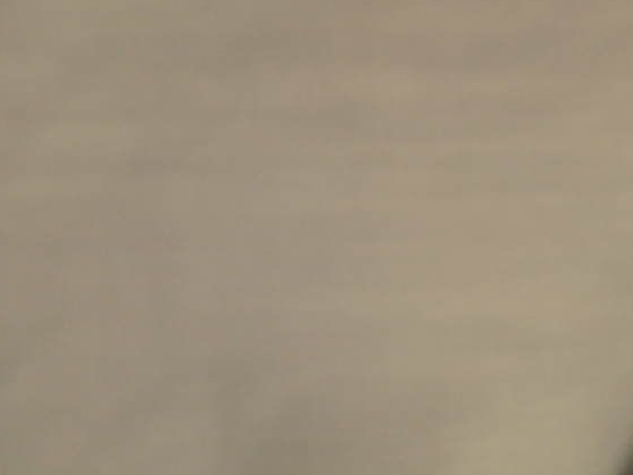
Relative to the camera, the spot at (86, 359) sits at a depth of 7 inches.
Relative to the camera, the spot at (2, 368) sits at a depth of 7 inches.
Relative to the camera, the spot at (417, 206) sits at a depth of 7 inches.
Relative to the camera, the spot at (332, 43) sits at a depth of 6 inches.
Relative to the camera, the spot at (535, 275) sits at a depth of 7 inches.
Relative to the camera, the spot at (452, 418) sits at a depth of 8 inches.
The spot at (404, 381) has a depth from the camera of 7 inches.
